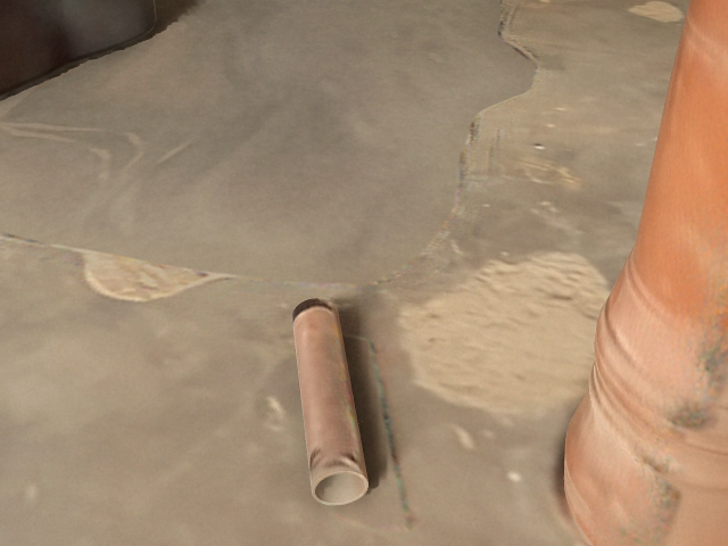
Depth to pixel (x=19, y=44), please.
Roughly 55.6 centimeters.
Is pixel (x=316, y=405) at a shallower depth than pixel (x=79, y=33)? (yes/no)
Yes.
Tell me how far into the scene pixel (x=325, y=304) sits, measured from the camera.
Roughly 38.9 centimeters.
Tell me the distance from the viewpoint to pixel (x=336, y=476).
Roughly 33.7 centimeters.
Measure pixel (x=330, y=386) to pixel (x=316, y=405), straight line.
Roughly 1.1 centimeters.
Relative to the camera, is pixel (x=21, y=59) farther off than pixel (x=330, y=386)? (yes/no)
Yes.
